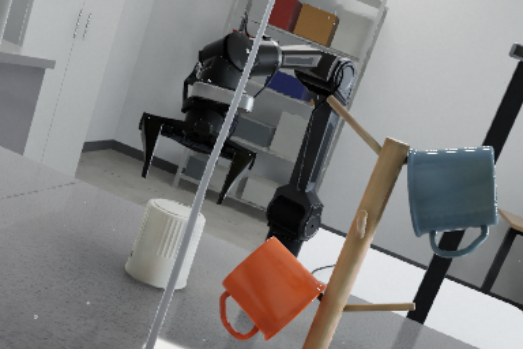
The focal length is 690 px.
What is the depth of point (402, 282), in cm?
171.1
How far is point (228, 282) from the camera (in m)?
0.60
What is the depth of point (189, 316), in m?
0.82
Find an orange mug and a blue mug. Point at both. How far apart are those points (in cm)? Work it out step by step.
Orange mug: pixel (264, 276), depth ≈ 58.4 cm
Blue mug: pixel (463, 195), depth ≈ 52.9 cm
Gap across the image ≈ 16.9 cm
Depth gap = 58.4 - 52.9 = 5.5 cm
Straight-line distance = √(gap across the image² + depth gap²) = √(16.9² + 5.5²) = 17.8 cm
